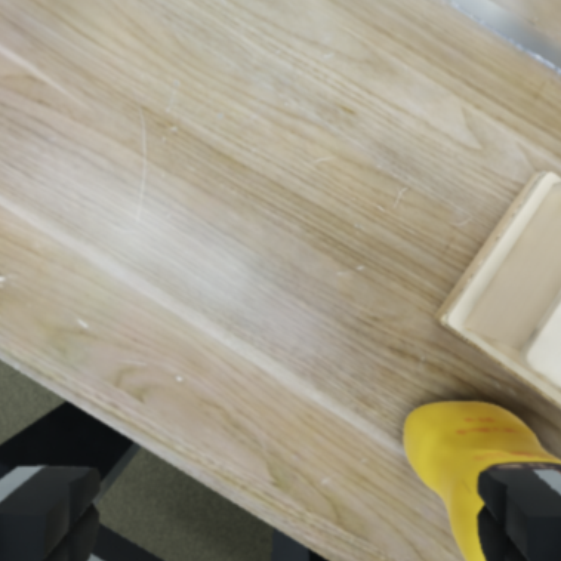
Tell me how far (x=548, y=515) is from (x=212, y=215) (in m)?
0.296

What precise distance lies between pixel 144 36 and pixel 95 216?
15.7 cm

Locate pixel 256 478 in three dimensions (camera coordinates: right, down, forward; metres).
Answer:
(-0.019, 0.165, 0.343)

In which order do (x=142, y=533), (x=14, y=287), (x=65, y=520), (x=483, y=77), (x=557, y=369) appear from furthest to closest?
(x=142, y=533) > (x=14, y=287) > (x=483, y=77) > (x=557, y=369) > (x=65, y=520)

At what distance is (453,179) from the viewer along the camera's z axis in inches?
12.46

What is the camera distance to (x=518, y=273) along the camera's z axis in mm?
266

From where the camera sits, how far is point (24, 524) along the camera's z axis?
68 mm

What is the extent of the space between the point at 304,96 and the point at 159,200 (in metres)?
0.150

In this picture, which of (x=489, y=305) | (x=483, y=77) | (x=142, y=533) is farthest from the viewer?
(x=142, y=533)

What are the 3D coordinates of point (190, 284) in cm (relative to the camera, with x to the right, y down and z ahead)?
(-7.5, 0.2, 33.2)

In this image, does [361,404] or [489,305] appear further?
[361,404]

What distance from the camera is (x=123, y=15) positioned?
0.316 metres

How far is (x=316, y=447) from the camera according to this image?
33.9cm

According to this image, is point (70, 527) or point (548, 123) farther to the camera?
point (548, 123)

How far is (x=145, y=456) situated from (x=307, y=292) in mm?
1152

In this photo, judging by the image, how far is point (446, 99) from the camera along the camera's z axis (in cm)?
31.1

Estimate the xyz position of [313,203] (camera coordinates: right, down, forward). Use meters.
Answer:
(0.028, -0.066, 0.323)

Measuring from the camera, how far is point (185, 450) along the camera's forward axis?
343 millimetres

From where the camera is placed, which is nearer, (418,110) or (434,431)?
(434,431)

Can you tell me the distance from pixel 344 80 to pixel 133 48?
17.9cm

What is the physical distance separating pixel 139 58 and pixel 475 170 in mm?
300

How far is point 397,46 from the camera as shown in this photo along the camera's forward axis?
309mm

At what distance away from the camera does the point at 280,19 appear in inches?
12.24
